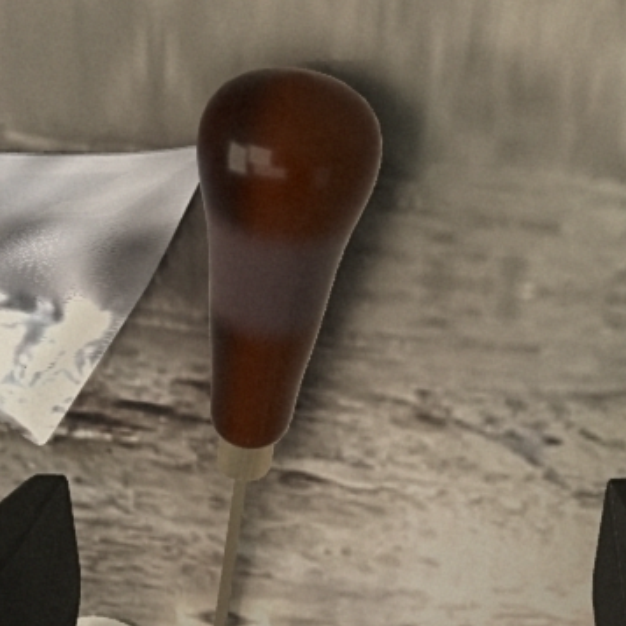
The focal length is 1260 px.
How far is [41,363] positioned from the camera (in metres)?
0.195

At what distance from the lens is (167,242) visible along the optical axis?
0.611 ft

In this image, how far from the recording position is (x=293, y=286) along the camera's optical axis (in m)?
0.167

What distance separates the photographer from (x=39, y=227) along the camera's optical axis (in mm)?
185

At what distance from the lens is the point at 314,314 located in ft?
0.570

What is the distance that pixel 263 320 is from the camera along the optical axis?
0.171 meters

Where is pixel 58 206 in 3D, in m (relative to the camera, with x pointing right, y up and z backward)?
(-0.037, 0.016, -0.183)

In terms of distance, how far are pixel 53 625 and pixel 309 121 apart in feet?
0.234

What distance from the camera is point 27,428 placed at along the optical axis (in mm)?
206

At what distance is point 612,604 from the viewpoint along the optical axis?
10.8 centimetres

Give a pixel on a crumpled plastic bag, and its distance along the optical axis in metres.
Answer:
[39,232], 0.186 metres

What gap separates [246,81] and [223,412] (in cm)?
5.1

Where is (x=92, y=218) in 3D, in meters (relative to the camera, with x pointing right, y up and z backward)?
(-0.032, 0.014, -0.183)
